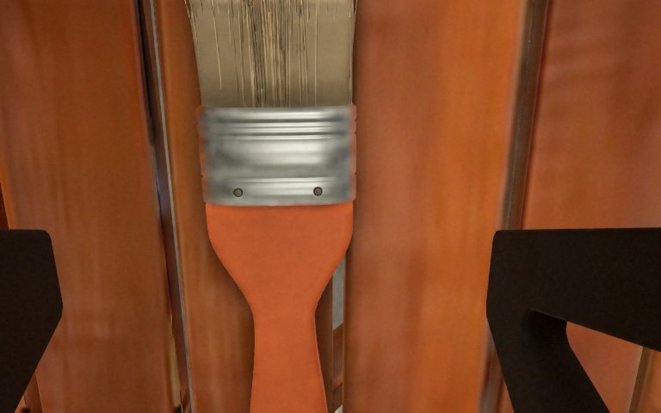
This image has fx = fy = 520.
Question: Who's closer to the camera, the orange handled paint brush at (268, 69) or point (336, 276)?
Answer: The orange handled paint brush at (268, 69)

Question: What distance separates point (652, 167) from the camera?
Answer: 0.131 metres

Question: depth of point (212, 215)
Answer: 0.121 metres

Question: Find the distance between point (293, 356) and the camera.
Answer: 0.132 metres

